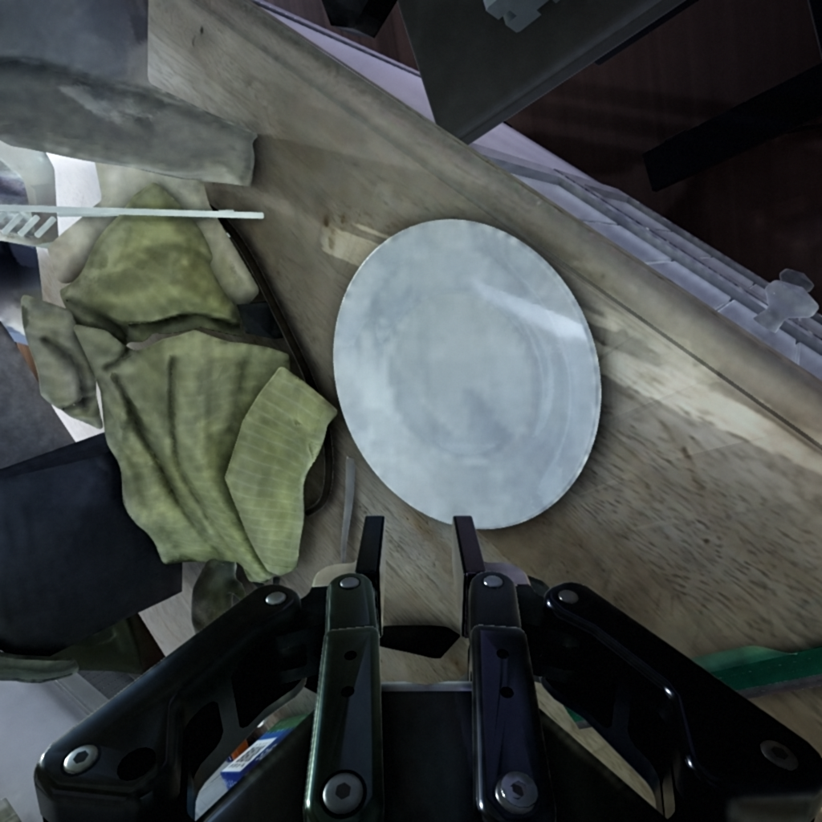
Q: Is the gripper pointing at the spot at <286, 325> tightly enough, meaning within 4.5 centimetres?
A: no
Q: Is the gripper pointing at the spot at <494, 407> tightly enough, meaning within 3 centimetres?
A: no
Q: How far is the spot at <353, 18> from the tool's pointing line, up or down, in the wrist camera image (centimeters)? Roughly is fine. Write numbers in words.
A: up twenty-four centimetres
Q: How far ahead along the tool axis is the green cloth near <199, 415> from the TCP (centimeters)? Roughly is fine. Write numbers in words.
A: eighteen centimetres
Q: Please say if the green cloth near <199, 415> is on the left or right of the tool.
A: left
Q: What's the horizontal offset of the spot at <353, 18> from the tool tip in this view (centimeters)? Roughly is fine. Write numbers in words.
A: left four centimetres
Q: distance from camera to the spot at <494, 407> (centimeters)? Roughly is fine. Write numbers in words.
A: twenty-seven centimetres
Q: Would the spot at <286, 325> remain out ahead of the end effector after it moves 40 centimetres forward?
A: no
